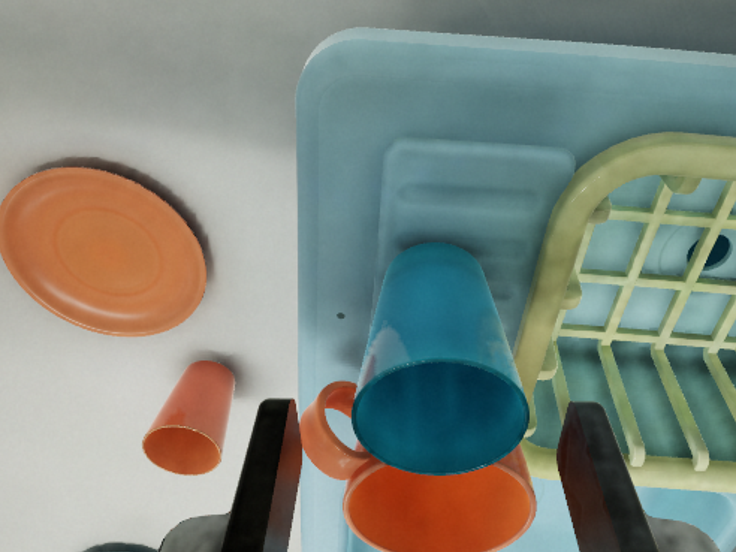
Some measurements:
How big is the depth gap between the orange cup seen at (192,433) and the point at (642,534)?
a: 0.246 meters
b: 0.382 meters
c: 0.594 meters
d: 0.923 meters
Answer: a: 0.246 meters
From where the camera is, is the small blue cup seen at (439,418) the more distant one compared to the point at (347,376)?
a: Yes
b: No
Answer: b: No
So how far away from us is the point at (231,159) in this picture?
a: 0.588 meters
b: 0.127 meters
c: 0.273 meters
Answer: c: 0.273 meters
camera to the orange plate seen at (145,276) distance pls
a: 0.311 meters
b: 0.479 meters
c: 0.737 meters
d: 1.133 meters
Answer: a: 0.311 meters
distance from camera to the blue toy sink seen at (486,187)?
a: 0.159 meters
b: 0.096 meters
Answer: a: 0.159 meters
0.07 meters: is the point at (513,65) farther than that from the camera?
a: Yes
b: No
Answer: a: Yes
